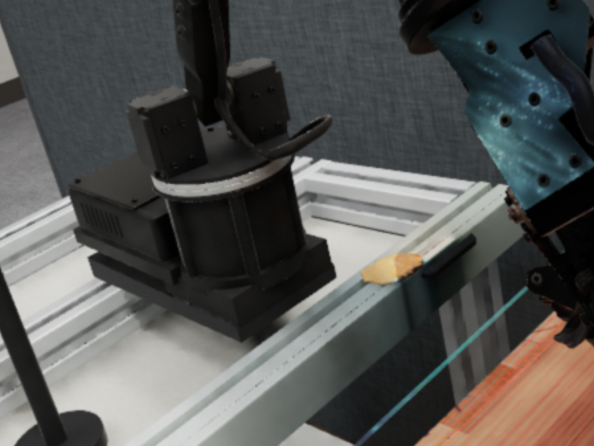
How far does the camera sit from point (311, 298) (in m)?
0.664

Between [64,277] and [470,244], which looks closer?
[470,244]

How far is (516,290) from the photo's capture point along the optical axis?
0.859m

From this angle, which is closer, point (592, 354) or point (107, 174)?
point (592, 354)

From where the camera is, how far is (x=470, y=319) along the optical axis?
71.5cm

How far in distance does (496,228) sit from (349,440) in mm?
645

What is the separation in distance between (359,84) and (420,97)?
79 millimetres

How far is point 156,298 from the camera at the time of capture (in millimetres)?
617

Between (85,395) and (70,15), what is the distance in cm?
78.7

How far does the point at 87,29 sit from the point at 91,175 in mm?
637

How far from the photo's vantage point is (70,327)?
63.3cm

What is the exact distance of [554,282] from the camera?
39.7 centimetres

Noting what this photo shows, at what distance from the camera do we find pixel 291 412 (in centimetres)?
51.8

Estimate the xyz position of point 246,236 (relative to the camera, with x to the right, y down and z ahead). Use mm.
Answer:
(-31, 8, 535)

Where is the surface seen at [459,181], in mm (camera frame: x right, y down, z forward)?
(133, -34, 701)

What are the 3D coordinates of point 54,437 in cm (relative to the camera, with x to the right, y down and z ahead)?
(-15.2, 13.4, 53.9)

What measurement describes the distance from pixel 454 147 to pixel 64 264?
0.394 m

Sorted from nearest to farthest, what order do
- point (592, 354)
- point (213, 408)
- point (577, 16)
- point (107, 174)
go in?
1. point (577, 16)
2. point (592, 354)
3. point (213, 408)
4. point (107, 174)

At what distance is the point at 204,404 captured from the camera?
0.505 m

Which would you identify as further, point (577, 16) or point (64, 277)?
point (64, 277)

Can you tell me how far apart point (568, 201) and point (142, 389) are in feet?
1.299

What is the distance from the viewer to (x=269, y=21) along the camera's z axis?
0.943 metres

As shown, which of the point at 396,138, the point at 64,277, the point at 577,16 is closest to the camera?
the point at 577,16
